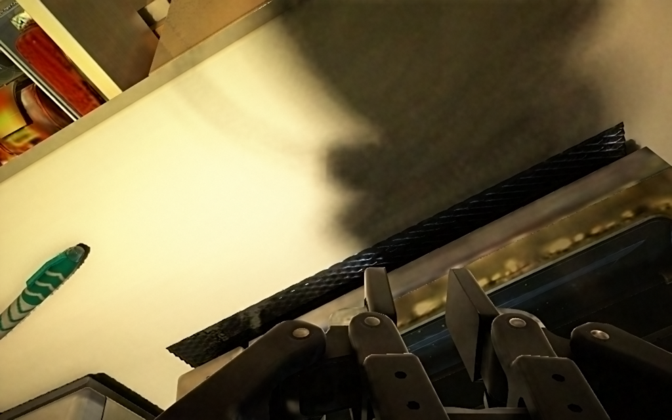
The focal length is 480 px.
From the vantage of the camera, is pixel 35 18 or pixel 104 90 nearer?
pixel 35 18

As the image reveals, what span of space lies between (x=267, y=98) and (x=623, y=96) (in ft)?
0.853

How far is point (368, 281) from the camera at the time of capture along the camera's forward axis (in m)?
0.154

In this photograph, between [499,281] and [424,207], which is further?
[424,207]

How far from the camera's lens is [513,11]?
295 mm

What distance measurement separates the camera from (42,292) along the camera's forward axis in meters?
0.346

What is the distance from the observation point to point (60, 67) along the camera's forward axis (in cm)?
41.1

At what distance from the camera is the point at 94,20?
1.197 ft

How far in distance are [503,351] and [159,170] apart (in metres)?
0.267

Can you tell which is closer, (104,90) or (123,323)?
(104,90)

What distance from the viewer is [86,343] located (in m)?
0.412

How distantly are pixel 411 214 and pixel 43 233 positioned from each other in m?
0.272

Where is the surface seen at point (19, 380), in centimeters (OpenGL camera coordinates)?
(-28.4, -15.3, -42.6)

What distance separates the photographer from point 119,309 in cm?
39.4

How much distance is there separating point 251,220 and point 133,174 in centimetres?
8.8

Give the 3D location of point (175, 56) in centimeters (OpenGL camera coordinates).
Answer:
(-10.9, 10.5, -32.3)

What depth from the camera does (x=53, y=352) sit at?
412 millimetres

